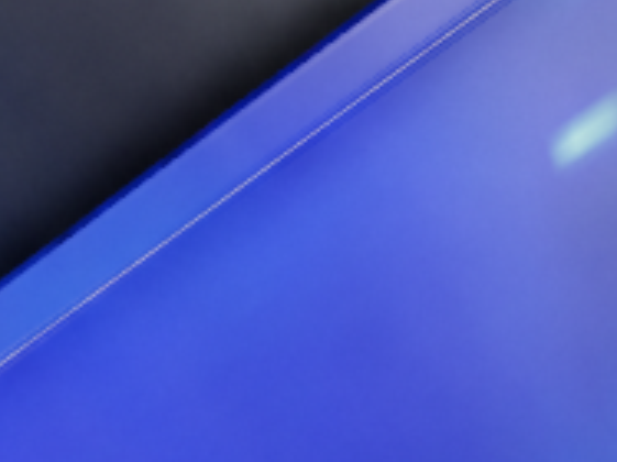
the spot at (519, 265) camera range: 250 millimeters
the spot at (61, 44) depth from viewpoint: 238 millimeters
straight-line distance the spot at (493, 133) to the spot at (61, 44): 64 millimeters
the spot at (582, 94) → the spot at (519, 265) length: 28 millimeters
